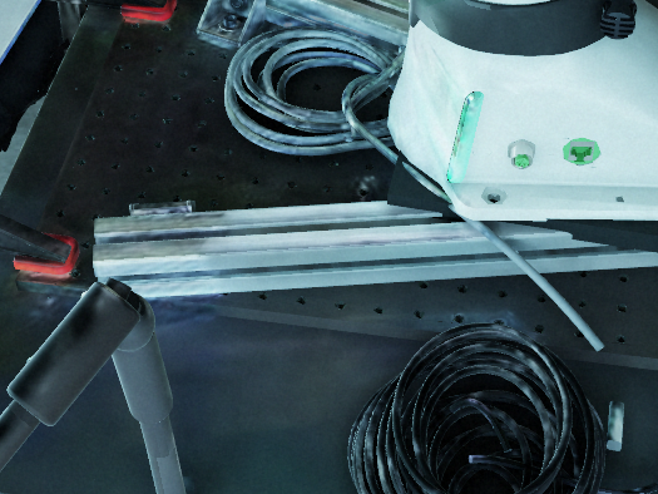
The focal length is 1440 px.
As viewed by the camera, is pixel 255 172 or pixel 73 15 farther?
pixel 73 15

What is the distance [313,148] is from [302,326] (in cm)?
14.1

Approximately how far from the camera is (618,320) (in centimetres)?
91.7

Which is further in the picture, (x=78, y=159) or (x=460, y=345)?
(x=78, y=159)

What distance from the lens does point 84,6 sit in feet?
3.84

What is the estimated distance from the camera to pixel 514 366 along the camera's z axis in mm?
872

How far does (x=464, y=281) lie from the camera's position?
3.084 feet

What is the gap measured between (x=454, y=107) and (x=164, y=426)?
286 mm

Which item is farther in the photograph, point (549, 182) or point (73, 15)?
point (73, 15)

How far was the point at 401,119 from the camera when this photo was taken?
945 millimetres

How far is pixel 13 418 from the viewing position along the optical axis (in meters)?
0.63

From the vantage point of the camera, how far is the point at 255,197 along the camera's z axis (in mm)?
992

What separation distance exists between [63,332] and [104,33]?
0.54m

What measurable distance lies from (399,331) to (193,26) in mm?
333

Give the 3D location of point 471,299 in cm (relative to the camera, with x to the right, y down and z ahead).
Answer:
(9.2, 3.3, 93.0)

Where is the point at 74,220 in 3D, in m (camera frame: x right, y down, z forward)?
(-0.173, -0.018, 0.980)

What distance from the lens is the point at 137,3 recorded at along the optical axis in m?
1.12
